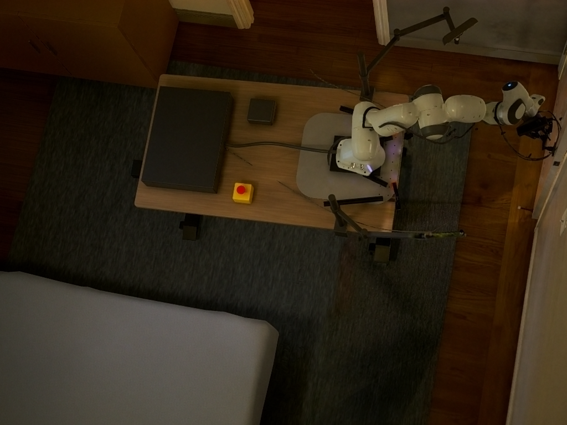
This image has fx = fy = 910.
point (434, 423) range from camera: 4.55 m
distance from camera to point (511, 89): 3.75 m
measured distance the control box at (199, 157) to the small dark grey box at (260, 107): 0.38 m
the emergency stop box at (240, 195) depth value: 4.17 m
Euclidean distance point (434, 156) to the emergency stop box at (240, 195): 1.29 m
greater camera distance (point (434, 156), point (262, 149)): point (434, 156)
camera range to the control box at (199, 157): 4.22 m
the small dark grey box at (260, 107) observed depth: 4.28 m
